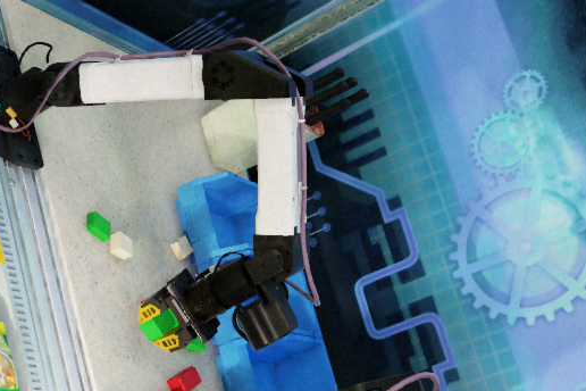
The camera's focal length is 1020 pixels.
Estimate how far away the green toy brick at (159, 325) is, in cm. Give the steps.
Real size ≈ 5.1 cm
Opposite edges: (143, 334), (173, 318)
Apparent size = √((173 − 143)² + (334 − 318)²) = 34 px
Distance = focal length × real size / apparent size = 1020 × 5.1 / 34 = 153.0 cm
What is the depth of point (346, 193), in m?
2.105
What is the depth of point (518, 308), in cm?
190.8
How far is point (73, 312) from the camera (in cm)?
151.6
